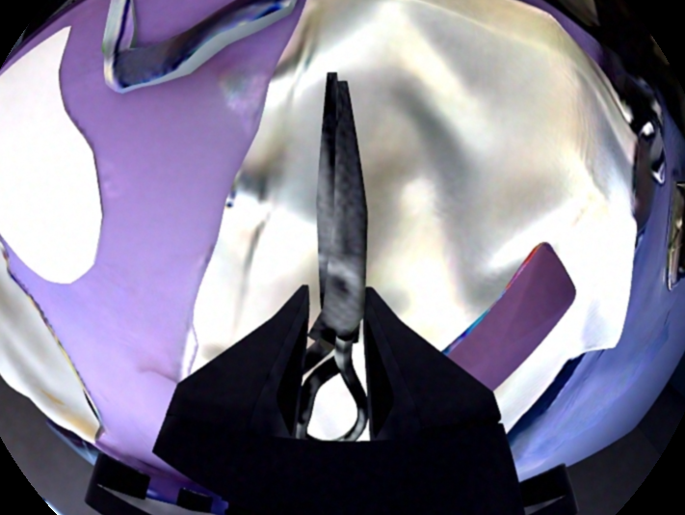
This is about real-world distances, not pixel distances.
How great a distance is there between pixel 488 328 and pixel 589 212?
10.5 centimetres

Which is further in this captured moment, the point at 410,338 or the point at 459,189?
the point at 459,189

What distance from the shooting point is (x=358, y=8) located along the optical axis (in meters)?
0.102

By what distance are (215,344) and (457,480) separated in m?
0.190

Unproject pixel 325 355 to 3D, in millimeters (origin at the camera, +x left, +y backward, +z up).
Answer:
(8, -116, -45)

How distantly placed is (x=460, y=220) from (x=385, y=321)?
0.267 feet

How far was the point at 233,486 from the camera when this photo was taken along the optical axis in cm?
3.1

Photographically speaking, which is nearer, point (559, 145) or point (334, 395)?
point (559, 145)

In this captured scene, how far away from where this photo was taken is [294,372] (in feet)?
0.312

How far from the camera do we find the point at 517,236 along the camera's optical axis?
13.2 cm

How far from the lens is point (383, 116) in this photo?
130mm

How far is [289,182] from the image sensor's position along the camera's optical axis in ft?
0.455

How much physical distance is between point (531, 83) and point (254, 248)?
19.6 centimetres

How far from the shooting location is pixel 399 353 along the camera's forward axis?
6.3 centimetres

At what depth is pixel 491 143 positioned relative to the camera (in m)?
0.125

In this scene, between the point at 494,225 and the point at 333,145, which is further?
the point at 494,225

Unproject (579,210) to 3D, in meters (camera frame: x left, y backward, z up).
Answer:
(-0.150, -0.117, 0.028)
